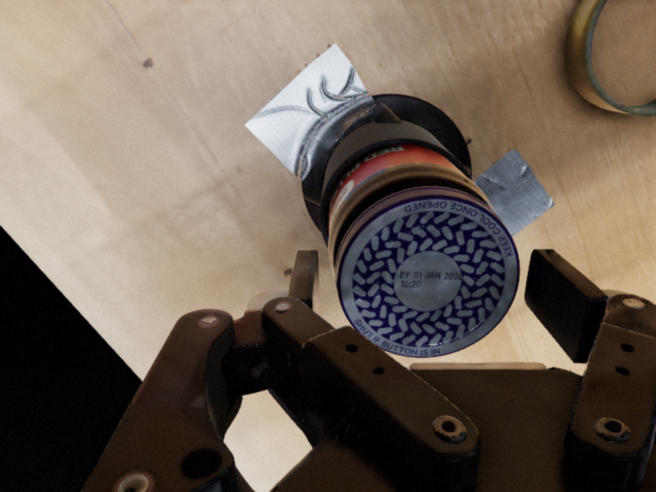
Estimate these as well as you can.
Query: Does the surface at (62,316) appear deeper in the image than the black holder at (417,121)? Format: JSON
Result: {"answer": true}
Query: Does the surface at (550,400) appear deeper in the image than the surface at (113,100)? Format: JSON
Result: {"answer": false}
Query: Does the surface at (556,120) appear deeper in the image than the surface at (14,375)? Format: JSON
Result: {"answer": false}
Query: Does the tape roll at (582,74) appear deeper in the image than the surface at (9,185)? Format: JSON
Result: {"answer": false}
Query: what is distance of the surface at (111,137) to the camera
Use inches. Format: JSON
Result: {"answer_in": 10.8}
